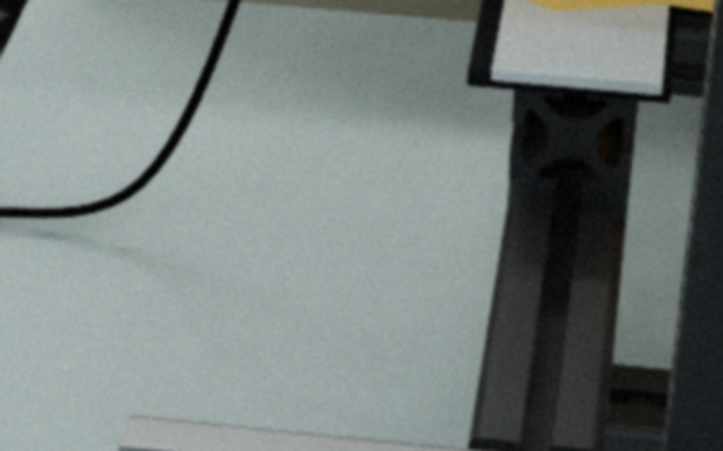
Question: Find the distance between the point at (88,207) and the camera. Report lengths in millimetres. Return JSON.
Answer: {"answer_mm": 1038}

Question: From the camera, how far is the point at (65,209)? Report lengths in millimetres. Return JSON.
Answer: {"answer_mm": 1041}

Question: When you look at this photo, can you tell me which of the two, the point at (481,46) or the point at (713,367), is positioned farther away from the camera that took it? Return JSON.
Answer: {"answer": "point at (481,46)"}

